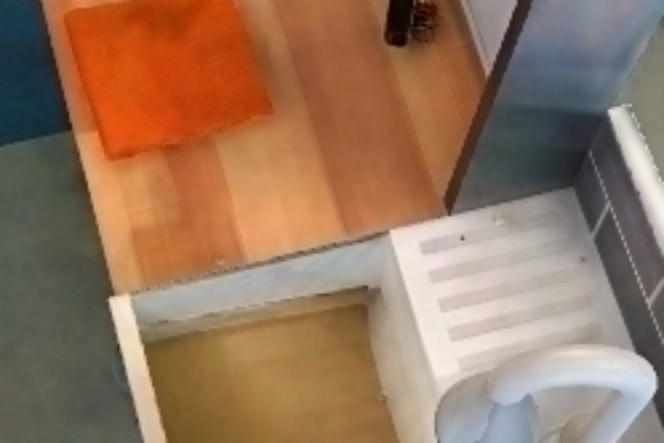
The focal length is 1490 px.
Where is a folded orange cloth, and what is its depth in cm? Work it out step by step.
Pixel: (166, 62)
Opposite edges: (85, 89), (250, 40)
Apparent span = √((250 − 85)² + (89 − 40)²) = 172 px
Actual span ≈ 10.6 cm
Distance from the camera = focal length × actual span / apparent span = 1490 × 10.6 / 172 = 91.8 cm
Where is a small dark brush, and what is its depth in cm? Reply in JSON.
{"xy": [404, 4], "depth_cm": 93.7}
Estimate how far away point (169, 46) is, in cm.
92.4
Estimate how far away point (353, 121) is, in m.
0.930
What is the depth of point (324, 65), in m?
0.943
